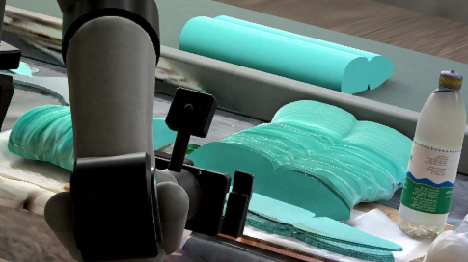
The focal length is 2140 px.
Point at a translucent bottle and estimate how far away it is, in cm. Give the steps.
Location: (434, 122)
Edges: (418, 236), (447, 88)
Apparent size = sqrt((447 - 418)^2 + (236 - 88)^2) = 151 px
Real size ≈ 20.0 cm
Distance = focal length * real size / apparent size = 2140 * 20.0 / 151 = 283.4 cm
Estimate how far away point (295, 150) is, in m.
2.96
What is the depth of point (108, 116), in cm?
179.0
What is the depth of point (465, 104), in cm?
365.5
